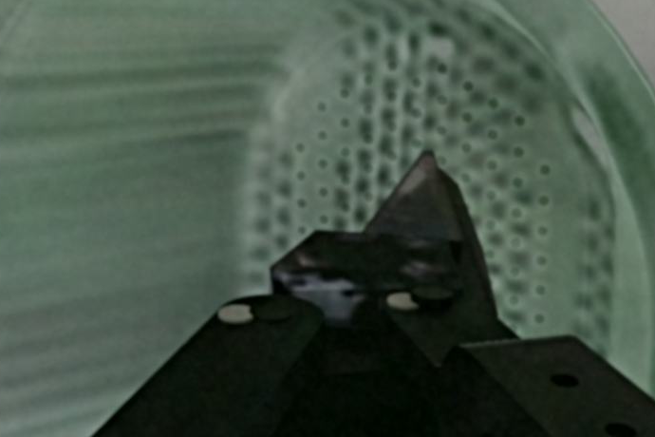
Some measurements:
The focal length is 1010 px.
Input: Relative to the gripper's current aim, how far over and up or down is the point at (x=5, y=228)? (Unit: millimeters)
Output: 133 mm left; 21 mm down
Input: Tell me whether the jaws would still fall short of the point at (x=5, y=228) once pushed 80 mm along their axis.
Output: No
